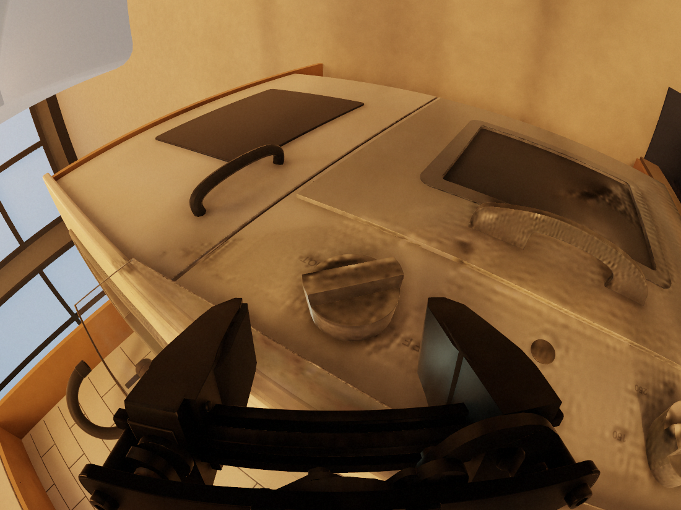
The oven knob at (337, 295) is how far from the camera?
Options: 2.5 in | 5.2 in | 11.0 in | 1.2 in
5.2 in
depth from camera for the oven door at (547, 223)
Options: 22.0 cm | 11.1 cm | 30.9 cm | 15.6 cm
15.6 cm
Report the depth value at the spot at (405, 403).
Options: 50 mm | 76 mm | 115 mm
115 mm
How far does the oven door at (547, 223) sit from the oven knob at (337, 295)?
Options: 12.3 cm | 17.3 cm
12.3 cm
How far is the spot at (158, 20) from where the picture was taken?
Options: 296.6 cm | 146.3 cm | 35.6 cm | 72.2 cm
72.2 cm
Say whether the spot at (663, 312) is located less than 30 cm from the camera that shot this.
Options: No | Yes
Yes
